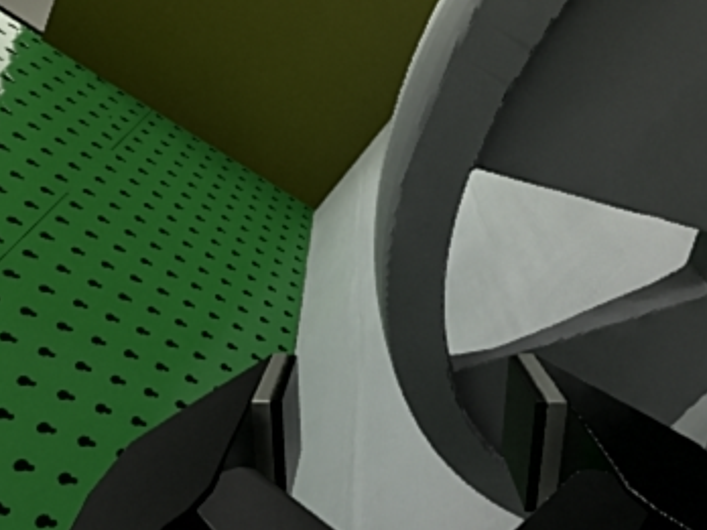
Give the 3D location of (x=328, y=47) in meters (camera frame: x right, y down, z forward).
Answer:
(-0.058, -0.505, 1.096)

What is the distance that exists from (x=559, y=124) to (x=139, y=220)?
36.84 inches

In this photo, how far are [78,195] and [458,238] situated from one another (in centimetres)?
67.9

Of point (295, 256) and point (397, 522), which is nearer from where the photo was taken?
point (397, 522)

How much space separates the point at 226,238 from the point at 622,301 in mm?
964

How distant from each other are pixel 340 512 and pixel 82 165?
782mm

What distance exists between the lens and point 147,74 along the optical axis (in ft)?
3.745

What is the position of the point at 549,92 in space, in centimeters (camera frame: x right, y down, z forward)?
(4.5, -3.9, 10.5)

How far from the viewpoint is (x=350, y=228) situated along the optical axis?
1030 mm

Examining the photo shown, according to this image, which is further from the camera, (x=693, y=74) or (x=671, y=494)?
(x=693, y=74)

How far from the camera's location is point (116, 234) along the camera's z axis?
2.829 ft

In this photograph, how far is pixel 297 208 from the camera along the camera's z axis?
1315 millimetres

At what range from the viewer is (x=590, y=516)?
0.059 m

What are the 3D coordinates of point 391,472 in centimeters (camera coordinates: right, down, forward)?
(4.2, 22.4, 51.7)

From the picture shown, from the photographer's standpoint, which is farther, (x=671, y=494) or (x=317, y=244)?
(x=317, y=244)

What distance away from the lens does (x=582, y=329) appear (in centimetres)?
14.6

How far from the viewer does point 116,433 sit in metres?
0.642

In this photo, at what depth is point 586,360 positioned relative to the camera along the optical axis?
151mm

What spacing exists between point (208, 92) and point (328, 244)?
1.576ft

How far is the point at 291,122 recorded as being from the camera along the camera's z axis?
3.963ft

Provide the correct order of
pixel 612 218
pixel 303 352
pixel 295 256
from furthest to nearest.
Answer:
pixel 295 256 → pixel 303 352 → pixel 612 218

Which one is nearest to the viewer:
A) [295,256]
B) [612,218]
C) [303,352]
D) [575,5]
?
[575,5]

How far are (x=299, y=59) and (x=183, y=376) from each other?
76.1 centimetres
